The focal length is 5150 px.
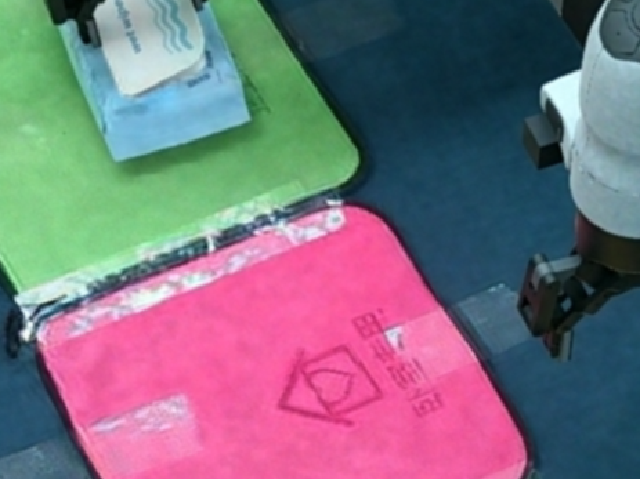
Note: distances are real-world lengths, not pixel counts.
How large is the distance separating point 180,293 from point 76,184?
128 millimetres

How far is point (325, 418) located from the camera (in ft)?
12.298

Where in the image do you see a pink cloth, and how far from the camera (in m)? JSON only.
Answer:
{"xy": [308, 475], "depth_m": 3.718}

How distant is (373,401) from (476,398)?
7.5cm

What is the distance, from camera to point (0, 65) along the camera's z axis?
12.902ft

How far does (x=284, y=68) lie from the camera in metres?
3.944

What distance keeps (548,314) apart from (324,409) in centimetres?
41.2

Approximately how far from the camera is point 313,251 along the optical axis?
151.15 inches

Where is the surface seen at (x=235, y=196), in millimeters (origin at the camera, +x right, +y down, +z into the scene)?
(-63, -32, 3867)

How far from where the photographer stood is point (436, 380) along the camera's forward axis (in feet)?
12.381

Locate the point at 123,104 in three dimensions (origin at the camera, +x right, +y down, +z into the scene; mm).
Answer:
(-147, -102, 3862)

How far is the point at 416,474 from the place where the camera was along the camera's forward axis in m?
3.723

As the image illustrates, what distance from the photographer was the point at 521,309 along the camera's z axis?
3.395m

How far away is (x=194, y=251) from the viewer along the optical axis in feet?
12.577

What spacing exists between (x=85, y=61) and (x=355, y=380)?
336 millimetres
